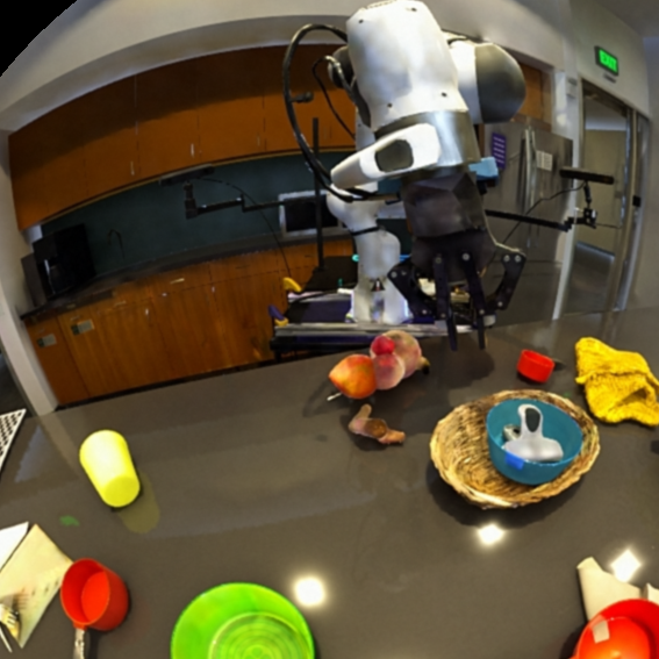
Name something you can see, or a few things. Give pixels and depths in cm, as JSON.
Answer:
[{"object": "red measuring cup", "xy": [84, 600], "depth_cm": 20.0}, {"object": "yellow knitted cloth", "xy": [607, 369], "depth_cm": 42.2}, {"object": "small green bowl", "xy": [229, 631], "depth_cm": 19.5}, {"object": "yellowish napkin", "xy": [51, 556], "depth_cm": 24.8}]

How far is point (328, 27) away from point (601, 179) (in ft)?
2.954

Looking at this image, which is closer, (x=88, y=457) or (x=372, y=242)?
(x=88, y=457)

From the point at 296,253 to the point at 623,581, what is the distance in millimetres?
2158

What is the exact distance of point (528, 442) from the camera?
311 mm

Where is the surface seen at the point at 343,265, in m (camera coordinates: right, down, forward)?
(0.064, -0.312, 1.593)

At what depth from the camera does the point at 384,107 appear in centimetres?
22.6

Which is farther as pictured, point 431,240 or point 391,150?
point 431,240

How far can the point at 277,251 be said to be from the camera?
2092 millimetres

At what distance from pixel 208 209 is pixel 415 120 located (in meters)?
0.970

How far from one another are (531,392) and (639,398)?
0.257 meters

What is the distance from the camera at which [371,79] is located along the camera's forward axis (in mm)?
216

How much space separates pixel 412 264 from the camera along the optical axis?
12.17 inches

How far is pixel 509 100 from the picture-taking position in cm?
24.6

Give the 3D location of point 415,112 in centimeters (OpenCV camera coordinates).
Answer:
(5.8, -16.9, 21.1)

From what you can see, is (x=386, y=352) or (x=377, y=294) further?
(x=377, y=294)

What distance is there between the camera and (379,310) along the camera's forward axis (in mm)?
847

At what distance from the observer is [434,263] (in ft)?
0.940
